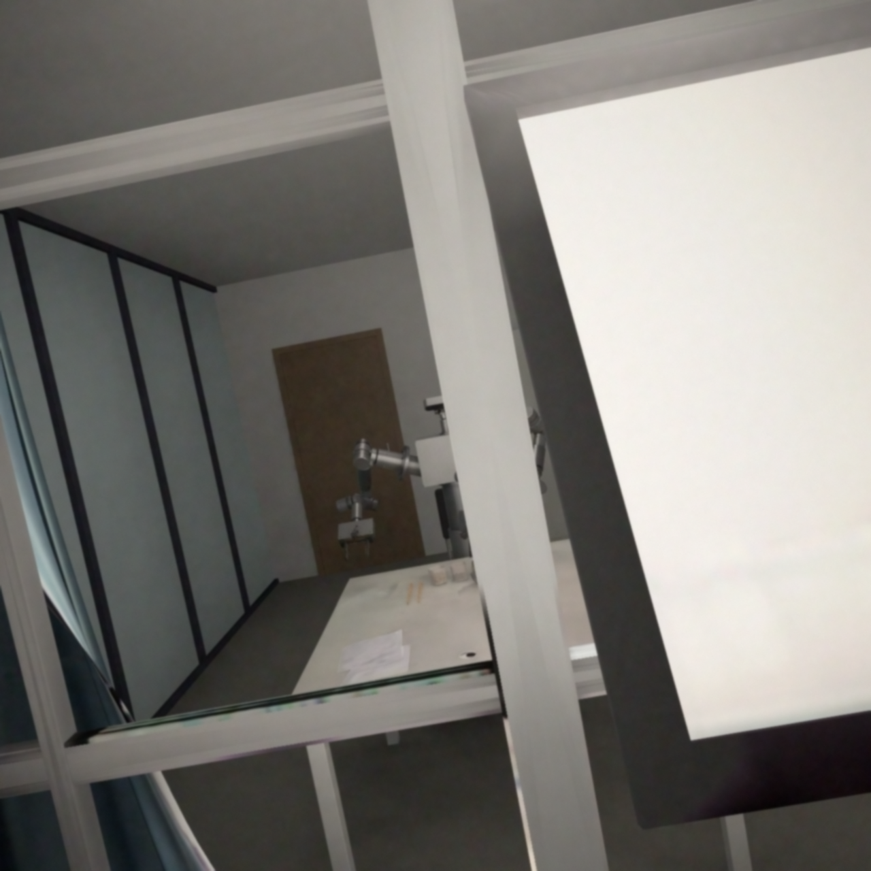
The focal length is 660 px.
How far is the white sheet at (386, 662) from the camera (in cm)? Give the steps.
Actual span ≈ 17.9 cm
Edge pixels: (349, 671), (408, 658)
Apparent span = sqrt((408 - 349)^2 + (671 - 658)^2) = 60 px
Depth = focal length * actual span / apparent span = 660 * 17.9 / 60 = 196.9 cm
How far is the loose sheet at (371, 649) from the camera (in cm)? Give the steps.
Actual span ≈ 19.7 cm
Edge pixels: (340, 658), (402, 642)
Apparent span = sqrt((402 - 340)^2 + (658 - 642)^2) = 64 px
Depth = focal length * actual span / apparent span = 660 * 19.7 / 64 = 203.2 cm
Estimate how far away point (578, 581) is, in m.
2.35
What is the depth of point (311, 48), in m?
2.29
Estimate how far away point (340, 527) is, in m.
2.79
